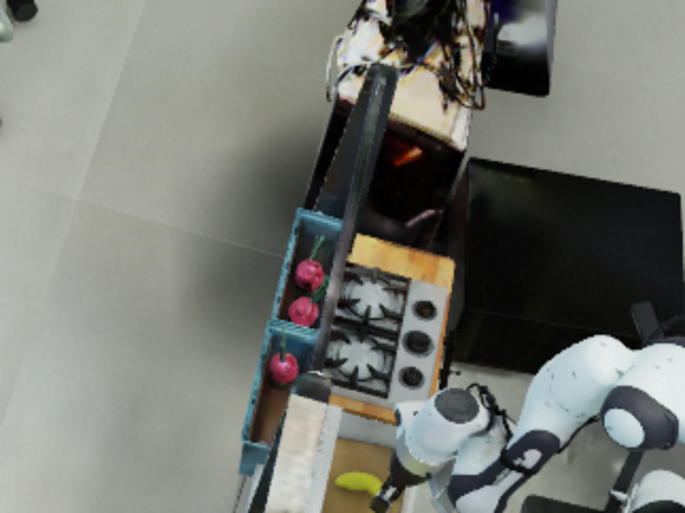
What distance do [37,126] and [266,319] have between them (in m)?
0.689

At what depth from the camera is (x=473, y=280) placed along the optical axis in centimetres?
520.6

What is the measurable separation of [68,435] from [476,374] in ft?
2.931

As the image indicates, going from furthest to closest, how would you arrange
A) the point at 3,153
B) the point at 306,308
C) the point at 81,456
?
the point at 3,153 > the point at 81,456 > the point at 306,308

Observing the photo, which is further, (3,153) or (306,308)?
(3,153)

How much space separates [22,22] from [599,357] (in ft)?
7.442

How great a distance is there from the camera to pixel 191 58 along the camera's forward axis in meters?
5.683

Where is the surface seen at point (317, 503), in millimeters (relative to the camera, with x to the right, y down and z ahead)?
(-44, 430, 4339)

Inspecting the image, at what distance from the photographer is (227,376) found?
5.168 meters

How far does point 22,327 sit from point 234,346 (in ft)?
1.460

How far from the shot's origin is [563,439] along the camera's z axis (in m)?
3.889

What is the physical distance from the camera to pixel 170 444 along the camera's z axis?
16.533 feet

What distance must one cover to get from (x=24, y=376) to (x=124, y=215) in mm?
484

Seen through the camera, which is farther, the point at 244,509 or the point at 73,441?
the point at 73,441

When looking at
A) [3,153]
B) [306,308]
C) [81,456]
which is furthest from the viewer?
[3,153]

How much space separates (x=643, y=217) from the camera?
212.97 inches

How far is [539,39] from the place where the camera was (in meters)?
5.675

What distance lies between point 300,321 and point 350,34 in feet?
3.150

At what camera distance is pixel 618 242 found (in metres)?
5.351

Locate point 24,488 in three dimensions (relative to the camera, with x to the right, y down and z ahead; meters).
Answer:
(-0.628, 0.459, 4.907)

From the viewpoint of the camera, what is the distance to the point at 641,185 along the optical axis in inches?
225.35

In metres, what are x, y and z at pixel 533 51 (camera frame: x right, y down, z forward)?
(0.437, -0.469, 5.709)

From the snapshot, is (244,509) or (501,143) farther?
(501,143)
